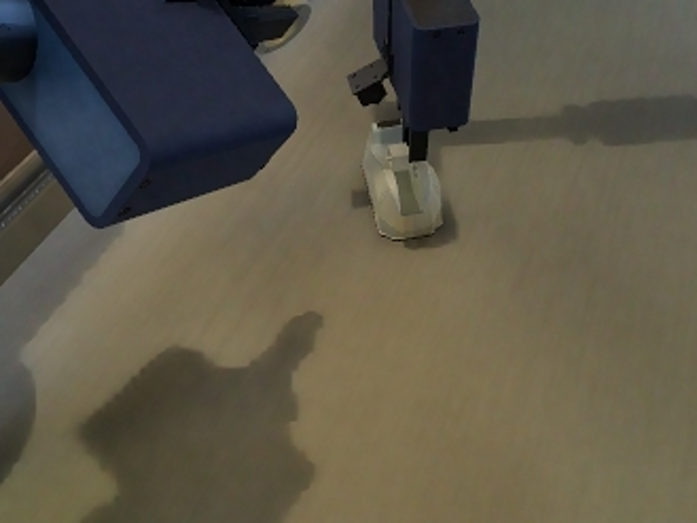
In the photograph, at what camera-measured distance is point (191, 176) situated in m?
0.265

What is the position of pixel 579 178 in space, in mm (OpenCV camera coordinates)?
(224, -80, 721)

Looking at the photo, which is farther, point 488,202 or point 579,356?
point 488,202

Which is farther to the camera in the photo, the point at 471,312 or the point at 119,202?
the point at 471,312

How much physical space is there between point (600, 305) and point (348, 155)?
0.986ft

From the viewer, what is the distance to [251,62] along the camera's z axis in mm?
292

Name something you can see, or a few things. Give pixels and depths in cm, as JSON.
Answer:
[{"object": "white tape dispenser", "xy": [390, 191], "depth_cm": 64.8}]

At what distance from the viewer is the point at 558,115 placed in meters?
0.794

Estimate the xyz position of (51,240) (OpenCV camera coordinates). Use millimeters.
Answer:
(-288, -20, 702)

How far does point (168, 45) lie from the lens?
0.264 meters

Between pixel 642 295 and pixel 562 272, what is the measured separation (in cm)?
6.7

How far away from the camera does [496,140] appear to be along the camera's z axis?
0.770m

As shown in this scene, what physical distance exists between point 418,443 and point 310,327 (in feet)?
0.458

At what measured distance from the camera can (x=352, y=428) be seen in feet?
1.769

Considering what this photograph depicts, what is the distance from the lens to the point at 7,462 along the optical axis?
534mm

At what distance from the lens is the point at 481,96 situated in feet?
2.715

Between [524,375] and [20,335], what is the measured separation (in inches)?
16.65

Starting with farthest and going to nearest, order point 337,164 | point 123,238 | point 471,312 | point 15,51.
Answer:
point 337,164, point 123,238, point 471,312, point 15,51
